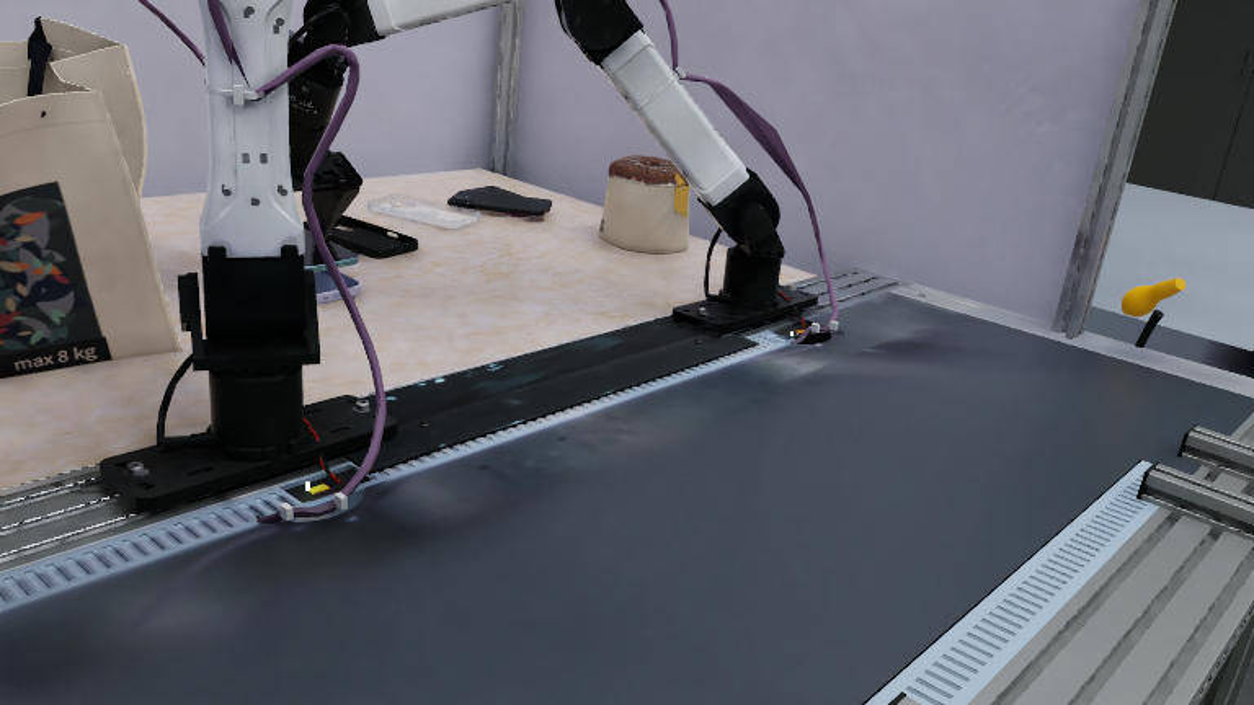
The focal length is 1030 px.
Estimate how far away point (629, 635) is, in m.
0.59
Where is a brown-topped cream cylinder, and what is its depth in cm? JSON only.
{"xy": [640, 190], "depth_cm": 137.0}
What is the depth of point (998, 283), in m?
1.31
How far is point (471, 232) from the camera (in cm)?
140.9
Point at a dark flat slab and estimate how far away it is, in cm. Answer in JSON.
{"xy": [461, 198], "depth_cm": 151.8}
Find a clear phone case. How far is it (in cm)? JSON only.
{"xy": [431, 208], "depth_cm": 149.3}
